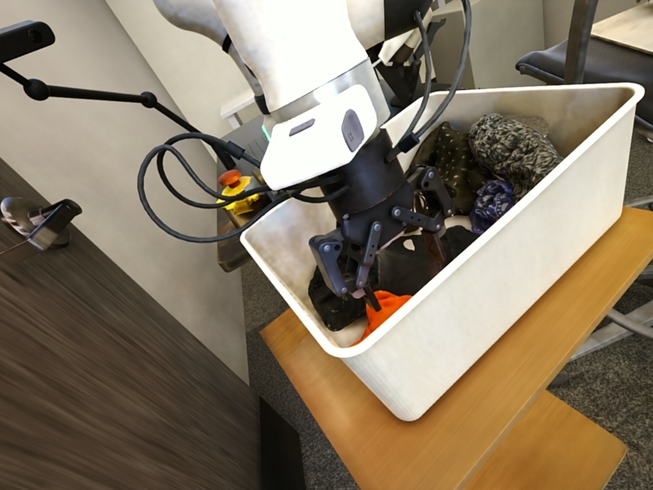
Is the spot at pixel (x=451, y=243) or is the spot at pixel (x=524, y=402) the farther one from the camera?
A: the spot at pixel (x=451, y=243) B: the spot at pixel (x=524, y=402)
A
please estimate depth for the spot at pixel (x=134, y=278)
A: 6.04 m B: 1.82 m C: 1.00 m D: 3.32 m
C
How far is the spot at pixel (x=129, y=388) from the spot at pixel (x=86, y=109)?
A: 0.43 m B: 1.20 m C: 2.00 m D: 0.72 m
B
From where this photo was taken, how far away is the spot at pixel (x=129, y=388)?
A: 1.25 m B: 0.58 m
B
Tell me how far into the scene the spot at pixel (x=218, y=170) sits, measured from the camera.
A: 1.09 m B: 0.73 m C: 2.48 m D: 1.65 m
A
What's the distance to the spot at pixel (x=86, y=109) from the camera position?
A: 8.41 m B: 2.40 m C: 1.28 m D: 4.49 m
C
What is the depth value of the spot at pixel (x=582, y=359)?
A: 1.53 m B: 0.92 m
B
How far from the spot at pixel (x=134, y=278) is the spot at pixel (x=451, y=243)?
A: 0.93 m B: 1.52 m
A
